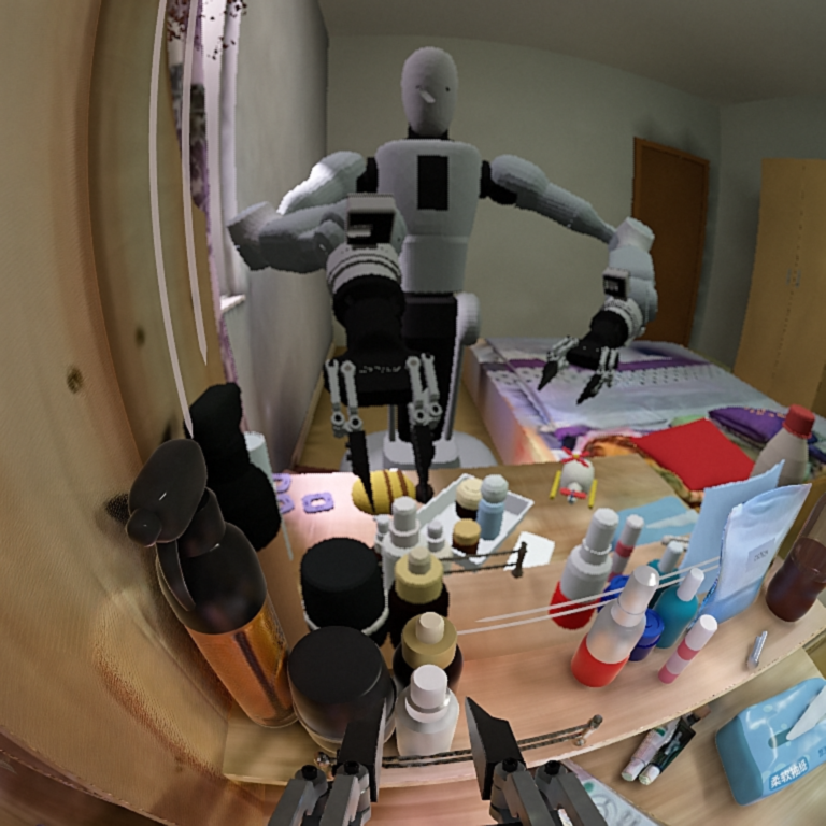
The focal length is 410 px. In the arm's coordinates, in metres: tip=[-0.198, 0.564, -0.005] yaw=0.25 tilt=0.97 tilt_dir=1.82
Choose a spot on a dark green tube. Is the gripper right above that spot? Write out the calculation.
Dark green tube: at (661, 762)
Where the gripper would land: (425, 708)
Gap right in the picture ~ 0.210 m
Gap up in the picture ~ -0.018 m
Picture right, in the arm's axes = (cos(yaw), sin(yaw)) = (cos(0.25), sin(0.25)) = (0.969, 0.247)
Picture up, in the arm's axes = (-sin(yaw), cos(yaw)) = (-0.247, 0.969)
Move = gap right * picture right + gap up * picture up = 0.210 * (0.969, 0.247) + (-0.018) * (-0.247, 0.969) = (0.208, 0.034) m
New position = tip + move = (-0.198, 0.564) + (0.208, 0.034) = (0.010, 0.598) m
Distance to move = sqrt(0.208**2 + 0.034**2) = 0.211 m
Lined up (within 0.02 m)? 0.211 >= 0.02, so no
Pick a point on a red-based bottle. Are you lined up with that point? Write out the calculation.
Red-based bottle: at (612, 627)
Where the gripper would land: (425, 708)
Gap right in the picture ~ 0.119 m
Gap up in the picture ~ 0.051 m
Picture right, in the arm's axes = (cos(yaw), sin(yaw)) = (cos(0.25), sin(0.25)) = (0.969, 0.247)
Picture up, in the arm's axes = (-sin(yaw), cos(yaw)) = (-0.247, 0.969)
Move = gap right * picture right + gap up * picture up = 0.119 * (0.969, 0.247) + 0.051 * (-0.247, 0.969) = (0.103, 0.079) m
New position = tip + move = (-0.198, 0.564) + (0.103, 0.079) = (-0.095, 0.643) m
Distance to move = sqrt(0.103**2 + 0.079**2) = 0.130 m
Lined up (within 0.02 m)? 0.130 >= 0.02, so no
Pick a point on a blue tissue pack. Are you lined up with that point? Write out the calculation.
Blue tissue pack: at (749, 732)
Where the gripper would land: (425, 708)
Gap right in the picture ~ 0.291 m
Gap up in the picture ~ -0.029 m
Picture right, in the arm's axes = (cos(yaw), sin(yaw)) = (cos(0.25), sin(0.25)) = (0.969, 0.247)
Picture up, in the arm's axes = (-sin(yaw), cos(yaw)) = (-0.247, 0.969)
Move = gap right * picture right + gap up * picture up = 0.291 * (0.969, 0.247) + (-0.029) * (-0.247, 0.969) = (0.289, 0.044) m
New position = tip + move = (-0.198, 0.564) + (0.289, 0.044) = (0.091, 0.608) m
Distance to move = sqrt(0.289**2 + 0.044**2) = 0.292 m
Lined up (within 0.02 m)? 0.292 >= 0.02, so no
